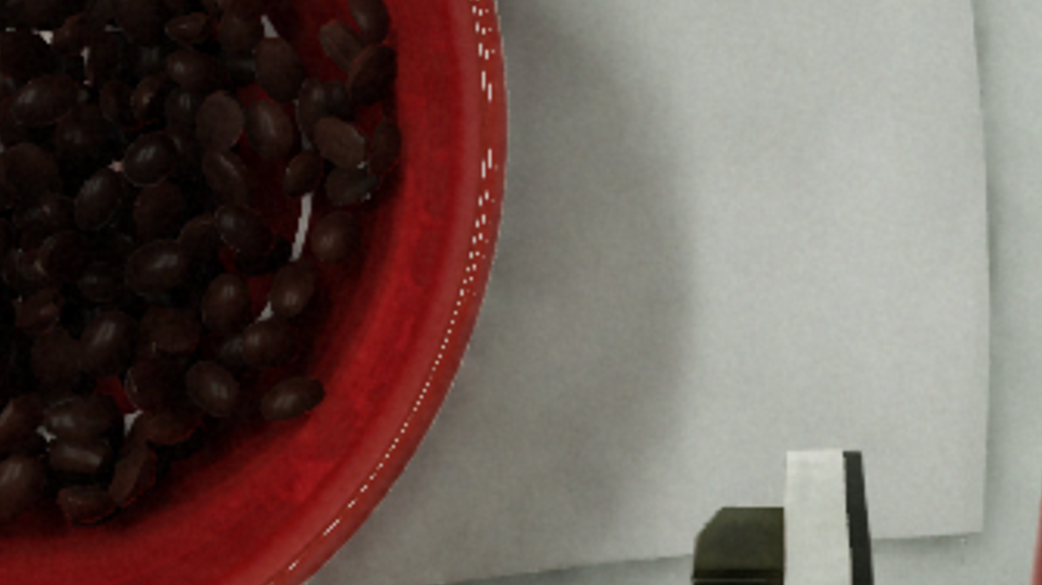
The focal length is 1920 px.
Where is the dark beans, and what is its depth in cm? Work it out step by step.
Pixel: (23, 91)
Edge pixels: (21, 28), (21, 294)
Apparent size = 294 - 28 = 266 px
Physical size: about 4.2 cm
Distance from the camera = focal length * physical size / apparent size = 1920 * 4.2 / 266 = 30.3 cm
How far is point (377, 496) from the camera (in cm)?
25.8
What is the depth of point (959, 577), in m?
0.314
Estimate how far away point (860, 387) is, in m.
0.310
